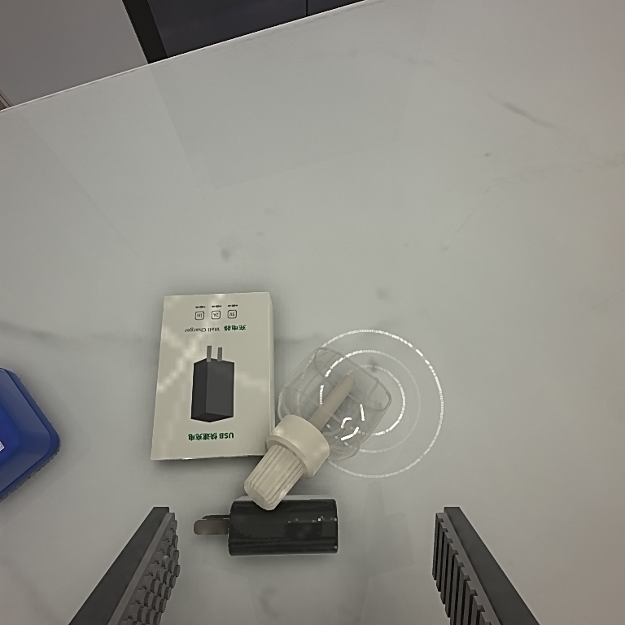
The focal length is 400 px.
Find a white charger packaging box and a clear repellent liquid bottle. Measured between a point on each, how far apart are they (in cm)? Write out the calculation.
White charger packaging box: at (191, 406), depth ≈ 18.4 cm
Clear repellent liquid bottle: at (316, 389), depth ≈ 17.8 cm
Gap across the image ≈ 5.8 cm
Depth gap = 18.4 - 17.8 = 0.6 cm
Total distance = sqrt(gap across the image^2 + depth gap^2) = sqrt(5.8^2 + 0.6^2) = 5.8 cm
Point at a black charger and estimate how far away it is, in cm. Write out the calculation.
Location: (311, 520)
Edges: (193, 527), (337, 524)
Size in pixels = sqrt((337 - 193)^2 + (527 - 524)^2) = 144 px
Physical size ≈ 6.0 cm
Distance from the camera = focal length * physical size / size in pixels = 400 * 6.0 / 144 = 16.7 cm
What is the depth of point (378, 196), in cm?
25.2
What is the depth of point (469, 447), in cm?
20.2
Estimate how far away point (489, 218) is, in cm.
24.7
